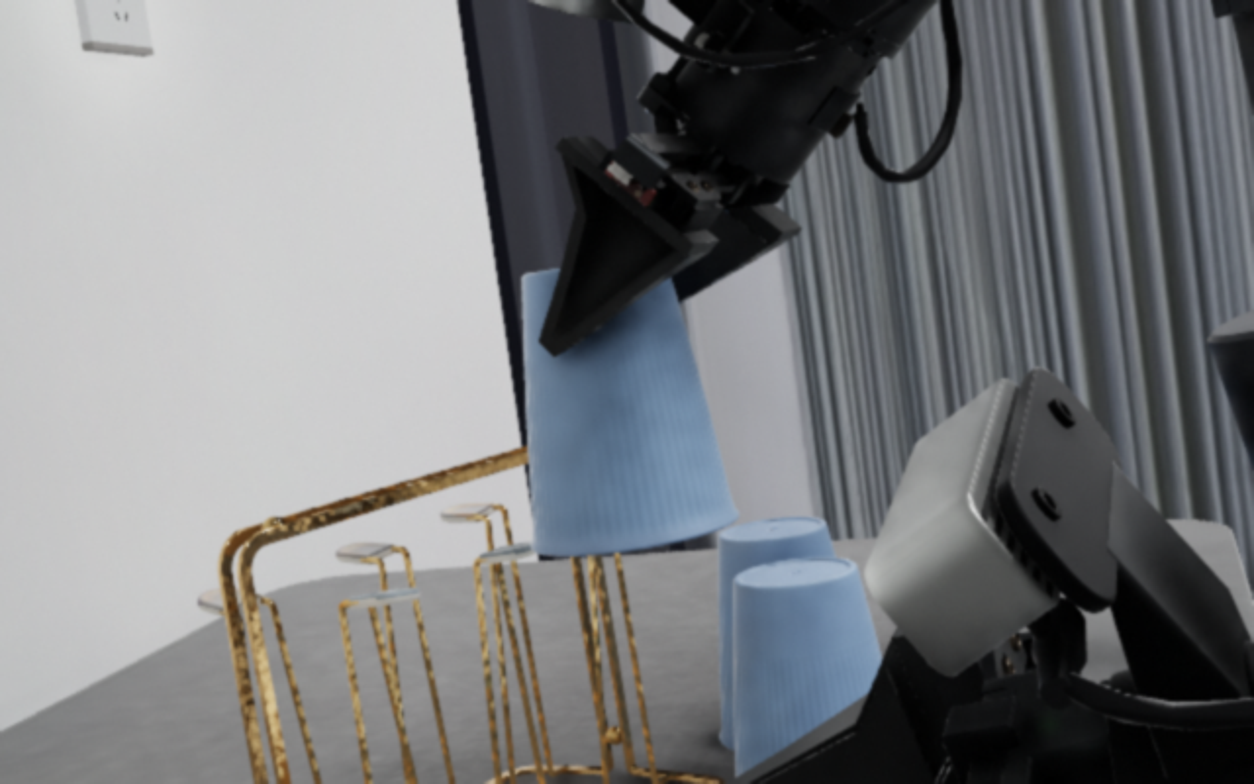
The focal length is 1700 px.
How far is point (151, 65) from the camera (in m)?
1.391
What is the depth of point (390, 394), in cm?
176.7
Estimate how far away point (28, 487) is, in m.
1.180
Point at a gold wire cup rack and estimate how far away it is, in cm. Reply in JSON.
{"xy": [465, 514], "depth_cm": 83.2}
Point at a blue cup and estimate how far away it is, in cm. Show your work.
Pixel: (604, 496)
Edge pixels: (527, 414), (709, 406)
Span in the image = √((709 − 527)² + (414 − 406)²) = 182 px
Real span ≈ 7.1 cm
Depth = focal length × real span / span in the image = 1700 × 7.1 / 182 = 66.3 cm
